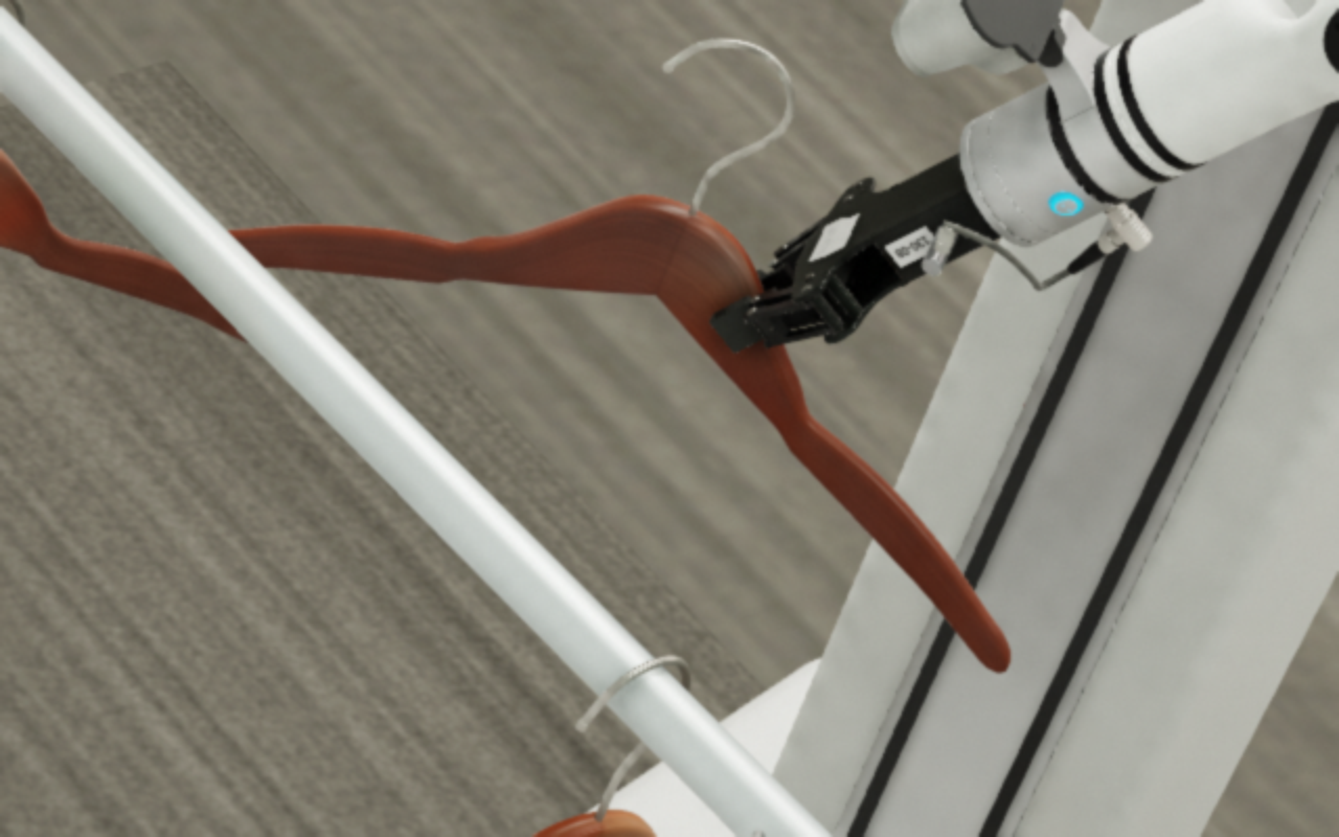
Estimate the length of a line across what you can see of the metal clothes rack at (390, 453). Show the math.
Actual size ≈ 2.5 cm
Edges: (283, 376), (328, 331)
Size in the image = √((328 - 283)² + (376 - 331)²) = 64 px
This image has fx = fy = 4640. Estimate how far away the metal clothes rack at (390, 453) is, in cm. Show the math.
Depth = focal length × actual size / size in the image = 4640 × 2.5 / 64 = 181.2 cm
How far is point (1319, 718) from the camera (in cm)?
379.1
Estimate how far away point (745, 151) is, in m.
1.918
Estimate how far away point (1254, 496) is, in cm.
250.5
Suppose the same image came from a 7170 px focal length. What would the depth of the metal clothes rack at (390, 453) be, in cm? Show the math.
Depth = focal length × actual size / size in the image = 7170 × 2.5 / 64 = 280.1 cm
